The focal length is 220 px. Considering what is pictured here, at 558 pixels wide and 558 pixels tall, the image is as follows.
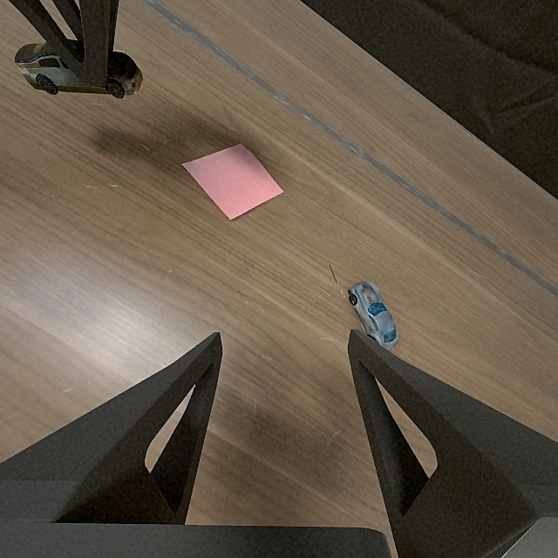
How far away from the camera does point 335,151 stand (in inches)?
11.73

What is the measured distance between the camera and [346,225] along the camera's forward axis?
0.260 metres

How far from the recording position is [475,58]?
0.373 meters

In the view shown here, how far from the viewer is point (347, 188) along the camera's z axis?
28.1cm

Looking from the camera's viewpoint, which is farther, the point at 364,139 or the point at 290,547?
the point at 364,139

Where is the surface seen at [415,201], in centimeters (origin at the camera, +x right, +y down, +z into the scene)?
(19.3, -10.9, 31.3)

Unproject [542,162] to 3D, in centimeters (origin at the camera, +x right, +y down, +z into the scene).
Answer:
(52.8, -23.3, 44.2)

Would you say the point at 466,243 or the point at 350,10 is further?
the point at 350,10

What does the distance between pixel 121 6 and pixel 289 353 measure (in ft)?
1.486

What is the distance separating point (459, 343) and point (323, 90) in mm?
396

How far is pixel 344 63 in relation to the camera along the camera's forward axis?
14.99 inches

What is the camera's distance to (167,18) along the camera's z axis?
28.7 centimetres

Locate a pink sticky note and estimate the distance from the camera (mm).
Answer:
[231, 181], 231 mm

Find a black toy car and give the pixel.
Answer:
(47,76)

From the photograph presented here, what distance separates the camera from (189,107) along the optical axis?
0.818 feet

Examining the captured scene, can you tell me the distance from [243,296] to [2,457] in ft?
0.555

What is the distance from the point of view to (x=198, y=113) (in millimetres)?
250

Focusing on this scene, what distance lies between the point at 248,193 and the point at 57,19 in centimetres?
27.8
